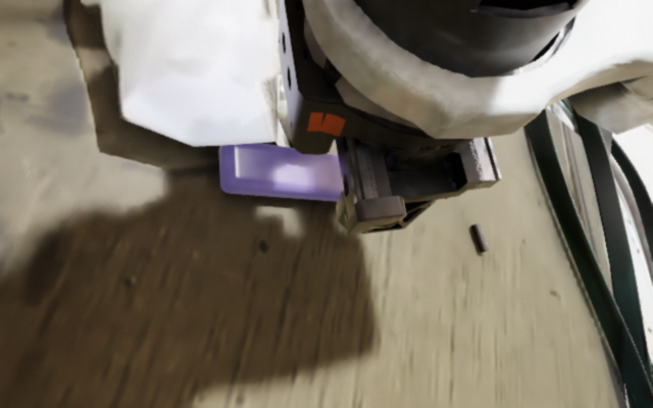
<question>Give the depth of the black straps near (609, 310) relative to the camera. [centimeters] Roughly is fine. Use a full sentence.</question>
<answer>Seen from the camera, the black straps near (609, 310) lie at a depth of 29 centimeters.</answer>
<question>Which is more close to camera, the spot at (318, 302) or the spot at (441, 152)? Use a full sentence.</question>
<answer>Out of the spot at (318, 302) and the spot at (441, 152), closest to the camera is the spot at (441, 152).</answer>
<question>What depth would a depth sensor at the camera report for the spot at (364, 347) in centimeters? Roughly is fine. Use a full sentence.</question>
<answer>The image puts the spot at (364, 347) at a depth of 18 centimeters.</answer>
